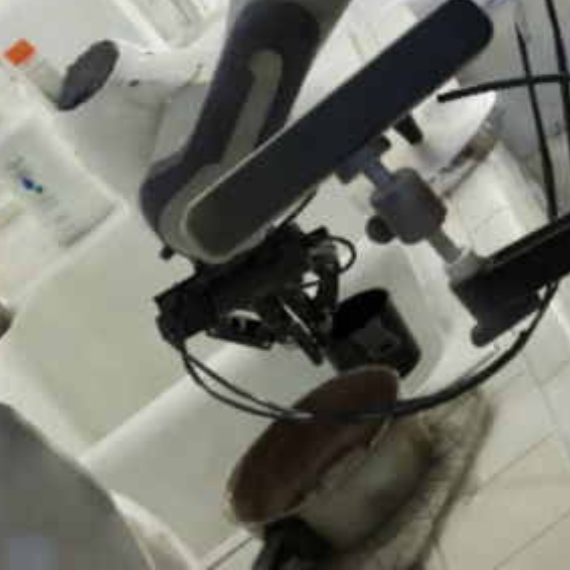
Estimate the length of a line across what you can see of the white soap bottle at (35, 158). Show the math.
Actual span ≈ 7.2 cm
Endpoints: (5, 185), (60, 137)
Span in pixels = √((60 − 5)² + (185 − 137)²) = 73 px
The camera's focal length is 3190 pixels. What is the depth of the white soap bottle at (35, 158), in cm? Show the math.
Depth = focal length × actual span / span in pixels = 3190 × 7.2 / 73 = 314.6 cm
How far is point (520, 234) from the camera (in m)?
2.49
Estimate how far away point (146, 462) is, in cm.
276.0
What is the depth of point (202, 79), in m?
2.39
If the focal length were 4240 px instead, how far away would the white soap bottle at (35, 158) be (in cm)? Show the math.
Depth = focal length × actual span / span in pixels = 4240 × 7.2 / 73 = 418.2 cm
